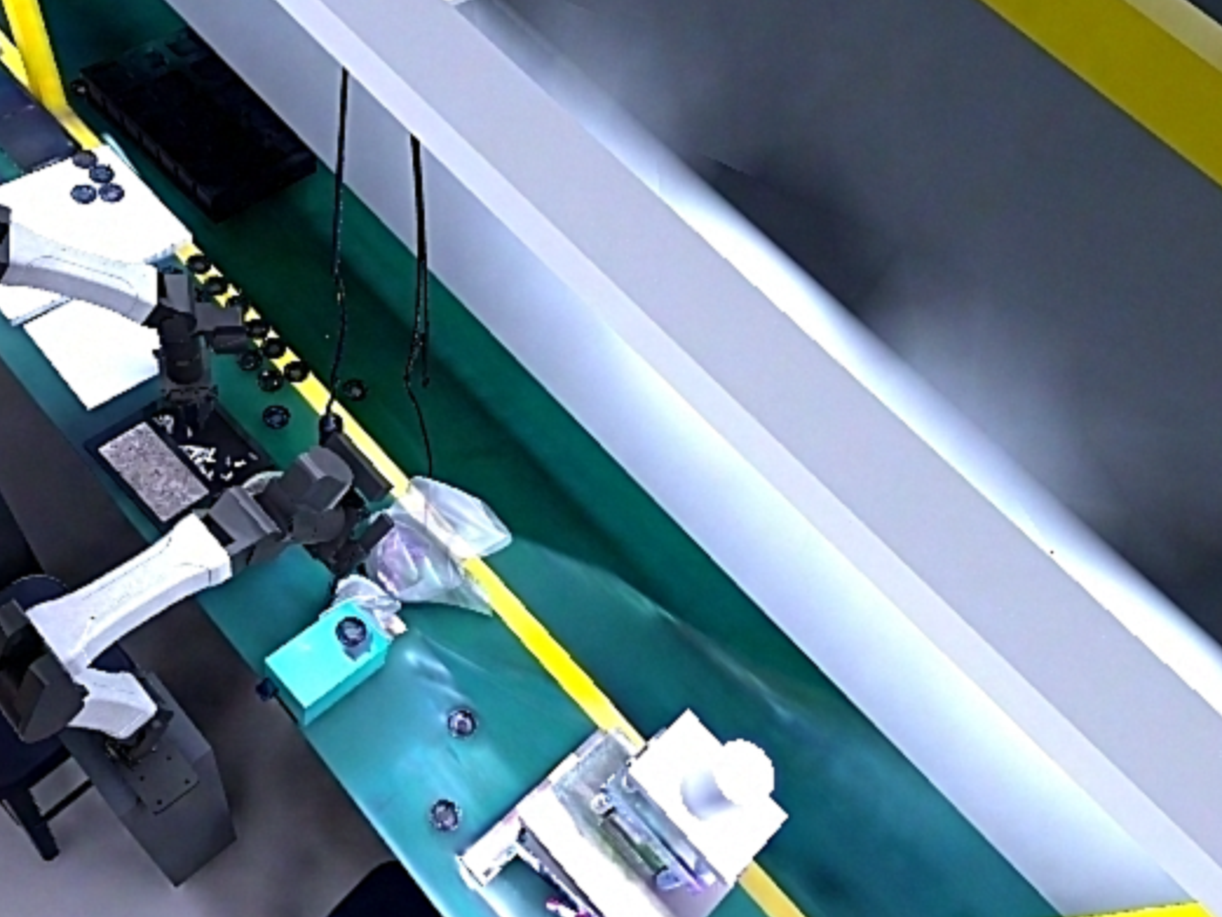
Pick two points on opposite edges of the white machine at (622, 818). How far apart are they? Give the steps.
Physical size: about 28.1 cm
Edges: (560, 765), (719, 902)
Apparent size = sqrt((719 - 560)^2 + (902 - 765)^2) = 210 px
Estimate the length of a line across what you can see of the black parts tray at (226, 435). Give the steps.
Physical size: about 20.1 cm
Edges: (122, 490), (234, 419)
Apparent size = sqrt((234 - 122)^2 + (490 - 419)^2) = 133 px
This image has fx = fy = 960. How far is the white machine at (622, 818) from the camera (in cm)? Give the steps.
Depth = focal length * physical size / apparent size = 960 * 28.1 / 210 = 128.5 cm
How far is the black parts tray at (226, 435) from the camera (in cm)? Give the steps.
Depth = focal length * physical size / apparent size = 960 * 20.1 / 133 = 145.1 cm
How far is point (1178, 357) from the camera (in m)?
0.59
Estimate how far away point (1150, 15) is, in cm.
47.7
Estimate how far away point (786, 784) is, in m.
1.46
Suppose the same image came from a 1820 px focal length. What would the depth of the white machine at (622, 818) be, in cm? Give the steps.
Depth = focal length * physical size / apparent size = 1820 * 28.1 / 210 = 243.5 cm
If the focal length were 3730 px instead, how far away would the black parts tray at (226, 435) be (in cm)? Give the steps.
Depth = focal length * physical size / apparent size = 3730 * 20.1 / 133 = 563.7 cm
